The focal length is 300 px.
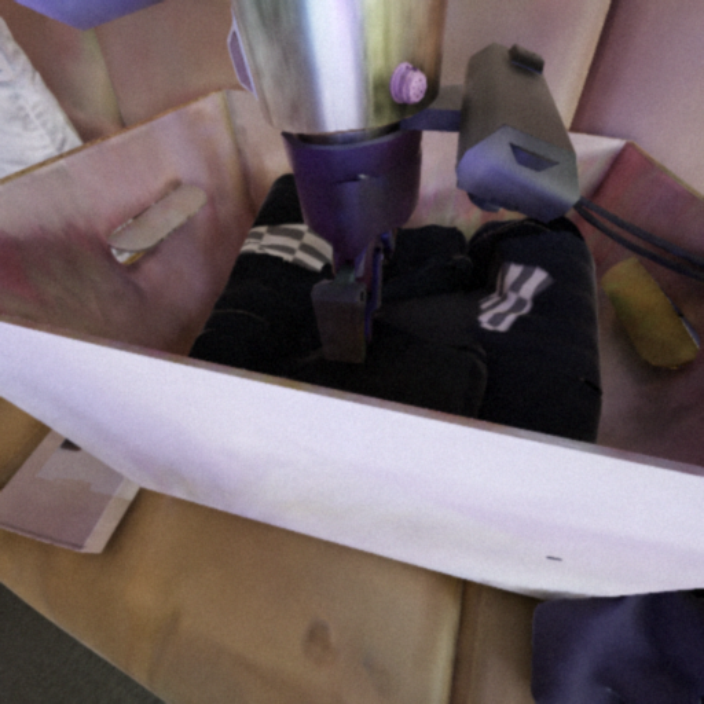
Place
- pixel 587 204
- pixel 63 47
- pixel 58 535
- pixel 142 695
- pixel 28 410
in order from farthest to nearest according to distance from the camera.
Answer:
1. pixel 142 695
2. pixel 63 47
3. pixel 58 535
4. pixel 587 204
5. pixel 28 410

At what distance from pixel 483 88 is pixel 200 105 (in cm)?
25.7

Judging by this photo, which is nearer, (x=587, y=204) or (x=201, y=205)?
(x=587, y=204)

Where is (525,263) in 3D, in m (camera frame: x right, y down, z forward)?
(0.135, -0.069, 0.232)

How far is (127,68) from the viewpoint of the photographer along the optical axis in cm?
39.2

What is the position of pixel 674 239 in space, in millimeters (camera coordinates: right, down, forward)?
(214, -74, 199)

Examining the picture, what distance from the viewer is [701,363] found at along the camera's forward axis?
0.558 feet

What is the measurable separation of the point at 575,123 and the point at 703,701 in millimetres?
462

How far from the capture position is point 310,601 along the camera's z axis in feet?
0.937

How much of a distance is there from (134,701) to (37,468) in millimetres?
585

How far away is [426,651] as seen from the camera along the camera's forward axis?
26.0cm

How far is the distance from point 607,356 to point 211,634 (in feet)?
1.415

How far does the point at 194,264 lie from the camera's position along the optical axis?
0.305 metres

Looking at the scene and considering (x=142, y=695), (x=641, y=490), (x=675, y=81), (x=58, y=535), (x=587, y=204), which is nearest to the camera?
(x=641, y=490)

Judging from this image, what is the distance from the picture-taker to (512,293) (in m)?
0.232

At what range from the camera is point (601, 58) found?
26.0 centimetres

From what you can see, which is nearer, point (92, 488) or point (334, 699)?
point (334, 699)

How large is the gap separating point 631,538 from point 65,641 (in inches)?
41.92

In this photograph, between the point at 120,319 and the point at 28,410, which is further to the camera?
the point at 120,319

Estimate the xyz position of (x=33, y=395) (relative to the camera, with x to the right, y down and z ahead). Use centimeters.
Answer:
(-16.1, 2.2, 15.2)

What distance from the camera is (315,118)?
12.2 centimetres

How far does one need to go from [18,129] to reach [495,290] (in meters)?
0.557

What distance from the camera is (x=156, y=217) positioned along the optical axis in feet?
0.768
